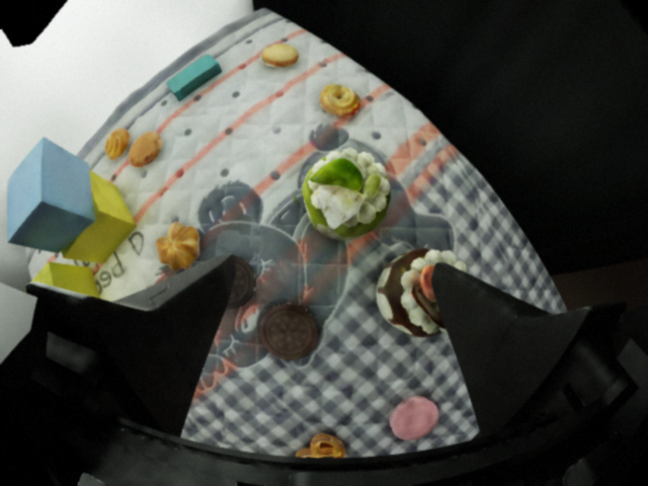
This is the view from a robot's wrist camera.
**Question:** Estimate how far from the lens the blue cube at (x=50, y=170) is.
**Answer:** 0.113 m

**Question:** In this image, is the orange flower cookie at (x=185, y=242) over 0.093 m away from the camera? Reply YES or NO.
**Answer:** YES

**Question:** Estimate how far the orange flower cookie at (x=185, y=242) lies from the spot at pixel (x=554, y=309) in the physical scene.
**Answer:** 0.386 m

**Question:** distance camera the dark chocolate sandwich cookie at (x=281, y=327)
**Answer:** 0.202 m

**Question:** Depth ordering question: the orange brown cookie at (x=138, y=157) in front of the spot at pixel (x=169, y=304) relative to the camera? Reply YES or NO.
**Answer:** NO

